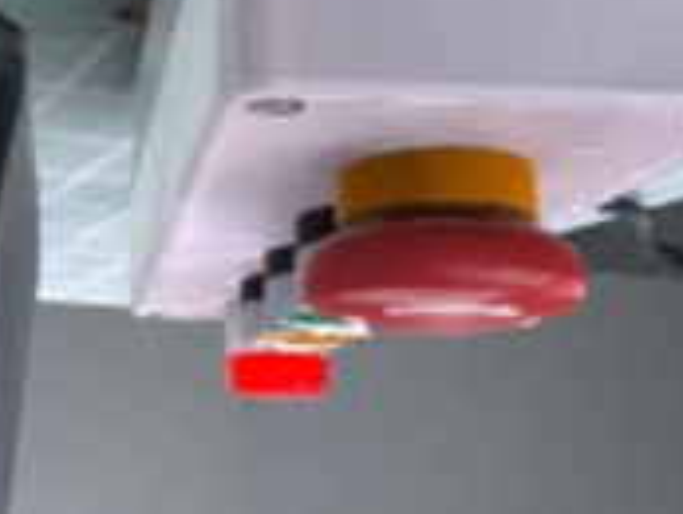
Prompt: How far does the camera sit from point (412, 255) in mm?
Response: Around 156 millimeters.

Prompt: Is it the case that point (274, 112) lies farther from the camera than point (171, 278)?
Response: No.

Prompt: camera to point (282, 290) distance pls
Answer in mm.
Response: Around 225 millimeters.

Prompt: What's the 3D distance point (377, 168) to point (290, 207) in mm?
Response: Around 34 millimeters.

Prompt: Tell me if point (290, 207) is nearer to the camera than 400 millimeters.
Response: Yes.

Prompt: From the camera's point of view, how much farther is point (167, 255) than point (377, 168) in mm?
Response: Around 69 millimeters.

